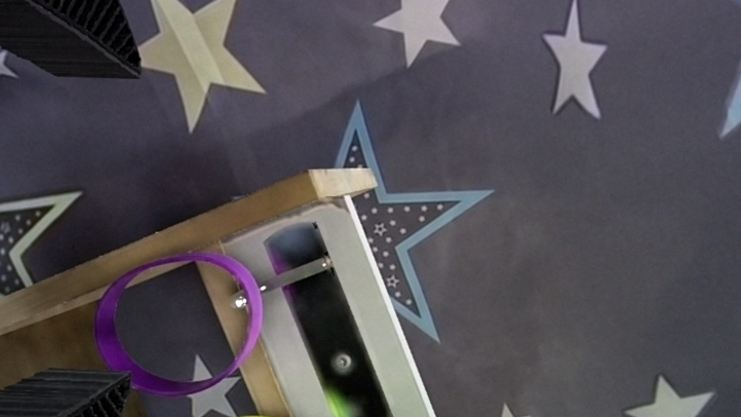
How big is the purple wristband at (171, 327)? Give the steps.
Physical size ≈ 7.4 cm
Edges: (99, 352), (260, 298)
Size in pixels = √((260 - 99)² + (352 - 298)²) = 170 px
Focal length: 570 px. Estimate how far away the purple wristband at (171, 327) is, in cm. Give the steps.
Depth = focal length · physical size / size in pixels = 570 · 7.4 / 170 = 24.8 cm
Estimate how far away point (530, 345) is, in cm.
44.8
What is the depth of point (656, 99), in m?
0.42
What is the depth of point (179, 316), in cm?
48.6
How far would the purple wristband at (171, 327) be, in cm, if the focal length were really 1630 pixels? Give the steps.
Depth = focal length · physical size / size in pixels = 1630 · 7.4 / 170 = 71.0 cm
